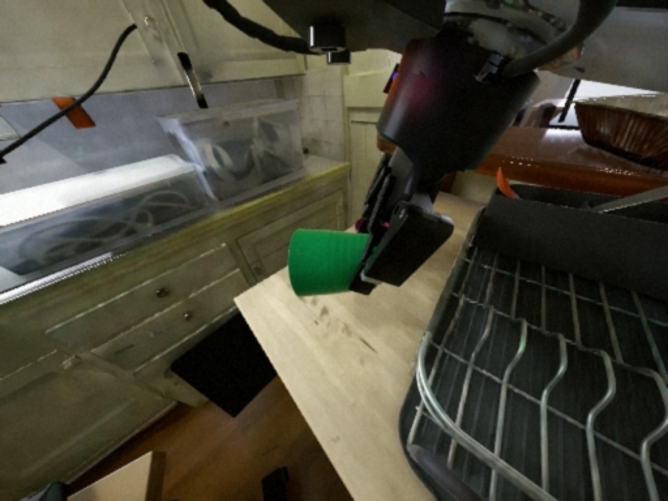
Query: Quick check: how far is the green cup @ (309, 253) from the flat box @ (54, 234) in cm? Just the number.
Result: 74.6
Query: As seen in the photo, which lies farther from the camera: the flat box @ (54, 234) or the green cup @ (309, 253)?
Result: flat box
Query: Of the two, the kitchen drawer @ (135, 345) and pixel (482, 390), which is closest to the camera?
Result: pixel (482, 390)
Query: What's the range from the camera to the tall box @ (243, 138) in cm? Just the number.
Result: 69.4
